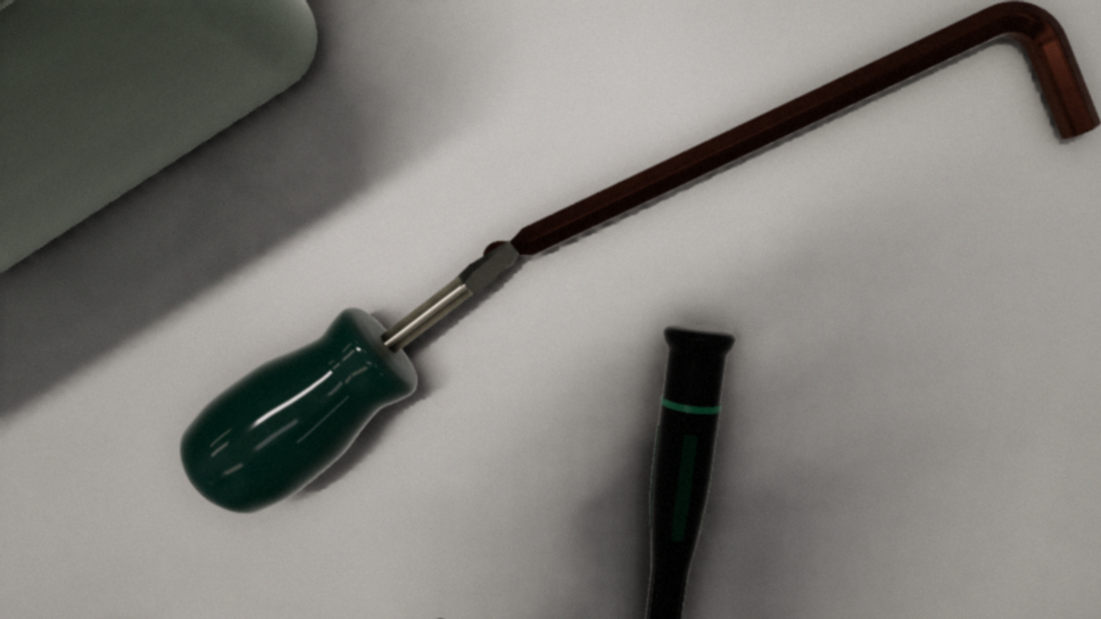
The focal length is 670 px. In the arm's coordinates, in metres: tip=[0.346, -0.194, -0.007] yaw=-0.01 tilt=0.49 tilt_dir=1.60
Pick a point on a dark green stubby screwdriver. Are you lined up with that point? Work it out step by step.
Dark green stubby screwdriver: at (270, 445)
Where the gripper would land: (597, 478)
Gap right in the picture ~ -0.078 m
Gap up in the picture ~ 0.018 m
Picture right, in the arm's axes = (cos(yaw), sin(yaw)) = (cos(-0.01), sin(-0.01)) = (1.000, -0.010)
Picture up, in the arm's axes = (-sin(yaw), cos(yaw)) = (0.010, 1.000)
Move = gap right * picture right + gap up * picture up = -0.078 * (1.000, -0.010) + 0.018 * (0.010, 1.000) = (-0.078, 0.019) m
Target = tip + move = (0.346, -0.194) + (-0.078, 0.019) = (0.268, -0.175) m
Distance to move = sqrt((-0.078)**2 + 0.019**2) = 0.080 m
Lined up (within 0.02 m)? 0.080 >= 0.02, so no
